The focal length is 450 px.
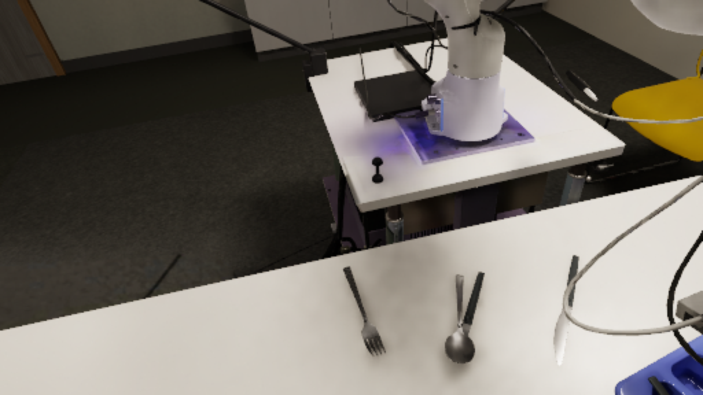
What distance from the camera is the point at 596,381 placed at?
603 mm

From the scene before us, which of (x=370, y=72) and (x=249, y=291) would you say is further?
(x=370, y=72)

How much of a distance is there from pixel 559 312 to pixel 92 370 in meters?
0.718

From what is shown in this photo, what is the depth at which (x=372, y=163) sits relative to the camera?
3.288 feet

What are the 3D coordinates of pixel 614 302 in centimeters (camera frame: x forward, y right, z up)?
(69.6, 40.4, -16.2)

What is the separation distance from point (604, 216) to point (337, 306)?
0.526 metres

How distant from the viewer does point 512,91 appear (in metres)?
1.208

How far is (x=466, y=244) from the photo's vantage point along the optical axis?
0.819 metres

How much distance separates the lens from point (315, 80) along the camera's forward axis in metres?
1.381

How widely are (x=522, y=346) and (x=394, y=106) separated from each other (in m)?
0.692

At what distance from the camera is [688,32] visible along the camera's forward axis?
1.352ft

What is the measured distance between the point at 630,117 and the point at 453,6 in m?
1.198

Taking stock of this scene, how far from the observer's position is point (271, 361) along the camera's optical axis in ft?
2.208

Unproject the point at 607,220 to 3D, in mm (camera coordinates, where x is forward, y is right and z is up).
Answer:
(833, 472, -42)

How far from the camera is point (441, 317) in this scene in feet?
2.310

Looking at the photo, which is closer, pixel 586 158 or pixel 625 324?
pixel 625 324

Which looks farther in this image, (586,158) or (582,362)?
(586,158)
